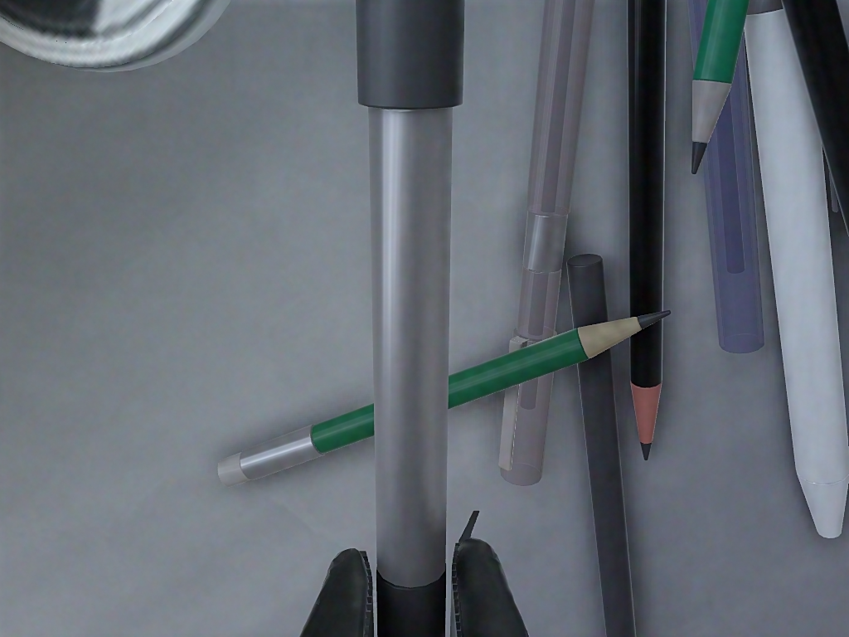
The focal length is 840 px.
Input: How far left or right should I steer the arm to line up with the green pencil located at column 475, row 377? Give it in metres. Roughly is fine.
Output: 0.01 metres to the right
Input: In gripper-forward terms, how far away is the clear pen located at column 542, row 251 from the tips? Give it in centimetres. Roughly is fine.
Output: Approximately 8 centimetres
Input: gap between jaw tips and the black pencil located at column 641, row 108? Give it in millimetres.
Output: Approximately 96 millimetres
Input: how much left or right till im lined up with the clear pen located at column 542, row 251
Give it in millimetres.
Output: 24 millimetres to the right
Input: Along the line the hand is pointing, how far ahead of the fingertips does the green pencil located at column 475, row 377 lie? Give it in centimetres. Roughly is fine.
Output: Approximately 7 centimetres
